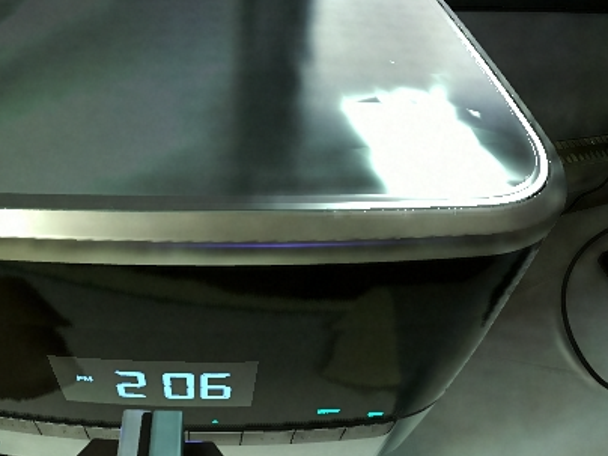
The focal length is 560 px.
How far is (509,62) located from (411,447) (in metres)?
0.445

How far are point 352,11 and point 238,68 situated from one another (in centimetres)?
5.3

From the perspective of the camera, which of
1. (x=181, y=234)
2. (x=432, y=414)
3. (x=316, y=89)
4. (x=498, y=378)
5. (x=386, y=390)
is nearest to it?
(x=181, y=234)

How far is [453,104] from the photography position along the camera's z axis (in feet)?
0.449

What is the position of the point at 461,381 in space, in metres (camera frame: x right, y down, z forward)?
(0.191, 0.185, 0.645)

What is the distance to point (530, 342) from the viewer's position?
0.692 m

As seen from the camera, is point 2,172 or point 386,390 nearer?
point 2,172

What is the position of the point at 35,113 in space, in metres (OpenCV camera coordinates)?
(-0.061, -0.025, 0.115)

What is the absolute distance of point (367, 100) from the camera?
5.26 inches

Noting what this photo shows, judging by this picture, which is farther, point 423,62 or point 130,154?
point 423,62

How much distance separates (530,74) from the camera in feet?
2.107

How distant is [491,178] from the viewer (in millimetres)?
119

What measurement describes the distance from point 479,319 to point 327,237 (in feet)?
0.185

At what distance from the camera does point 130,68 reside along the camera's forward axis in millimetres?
132

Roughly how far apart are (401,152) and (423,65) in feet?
0.136

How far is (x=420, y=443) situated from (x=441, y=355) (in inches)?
19.43

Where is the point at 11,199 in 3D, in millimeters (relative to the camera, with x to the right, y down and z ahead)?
(-56, -4, 97)

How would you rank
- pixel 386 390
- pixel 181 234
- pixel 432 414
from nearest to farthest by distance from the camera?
pixel 181 234
pixel 386 390
pixel 432 414

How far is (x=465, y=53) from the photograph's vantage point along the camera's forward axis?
0.158 meters

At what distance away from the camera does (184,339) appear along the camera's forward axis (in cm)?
12.4

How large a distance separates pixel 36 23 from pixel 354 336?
12.6 centimetres

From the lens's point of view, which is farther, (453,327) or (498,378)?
(498,378)

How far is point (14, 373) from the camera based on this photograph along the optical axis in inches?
5.21
